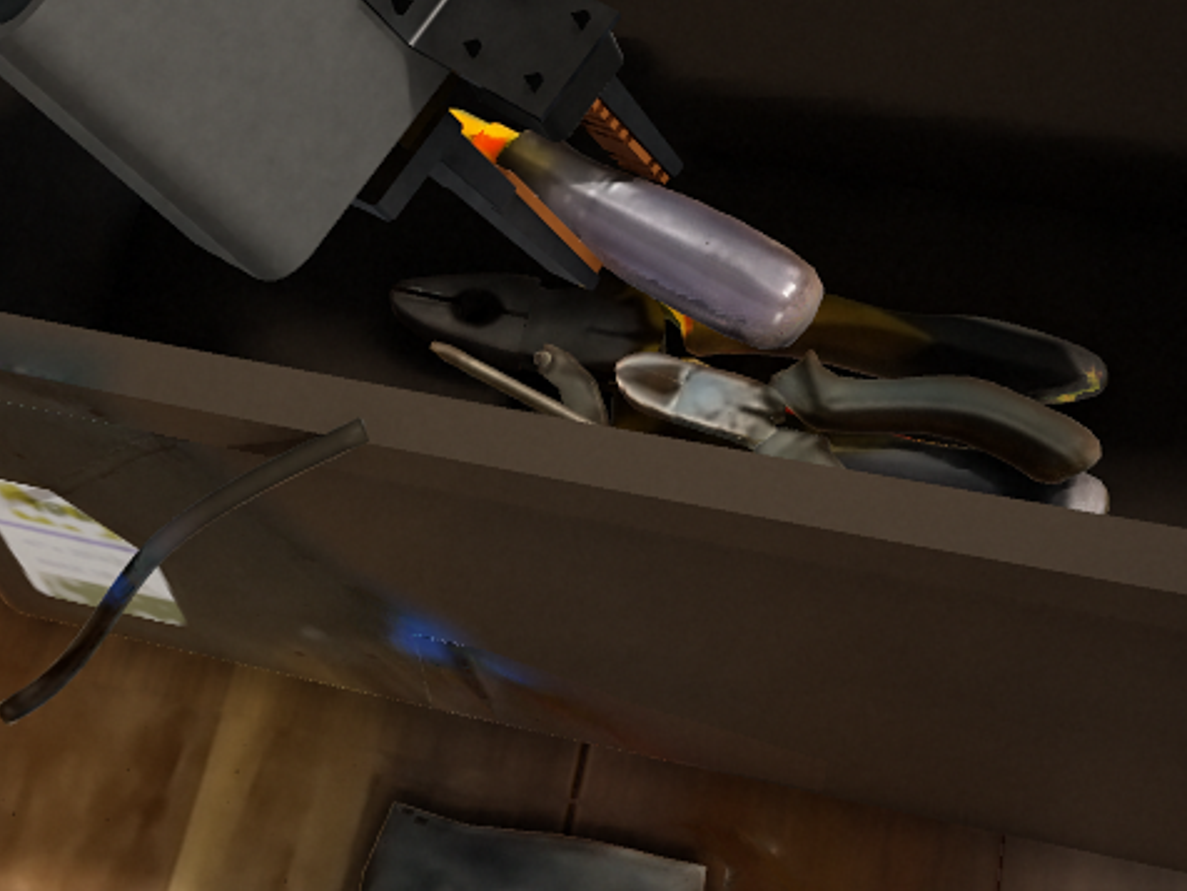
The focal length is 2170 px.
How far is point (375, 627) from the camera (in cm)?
54.9
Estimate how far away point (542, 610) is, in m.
0.507
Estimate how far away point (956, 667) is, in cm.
47.2
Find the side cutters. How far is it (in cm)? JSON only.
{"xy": [879, 403], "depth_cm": 58.4}
